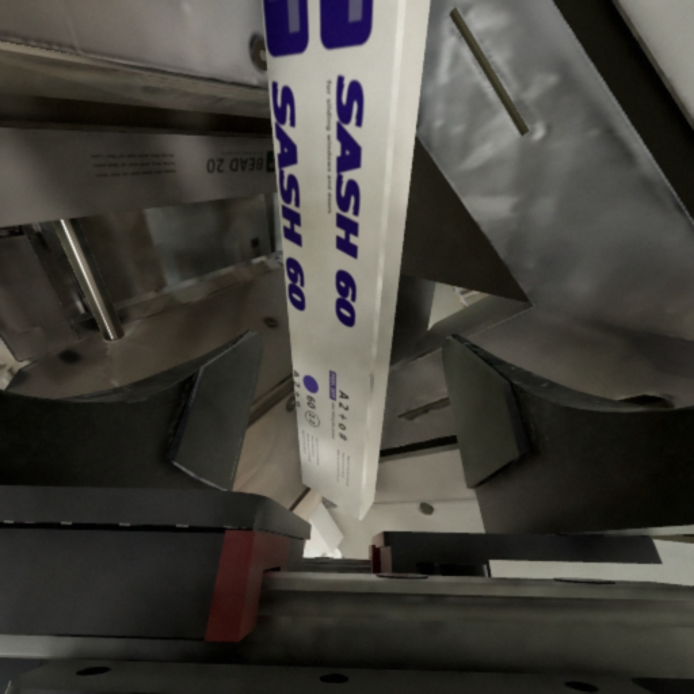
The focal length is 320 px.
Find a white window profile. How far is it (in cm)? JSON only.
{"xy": [350, 75], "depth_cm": 10.8}
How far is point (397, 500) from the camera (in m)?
0.26
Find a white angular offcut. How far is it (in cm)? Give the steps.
Location: (320, 541)
Edge pixels: (320, 550), (329, 514)
Size in pixels = sqrt((329 - 320)^2 + (550 - 514)^2) = 37 px
Real size: about 4.1 cm
Distance from the camera = focal length * real size / size in pixels = 320 * 4.1 / 37 = 35.5 cm
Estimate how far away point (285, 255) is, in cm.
16.1
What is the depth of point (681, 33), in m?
0.09
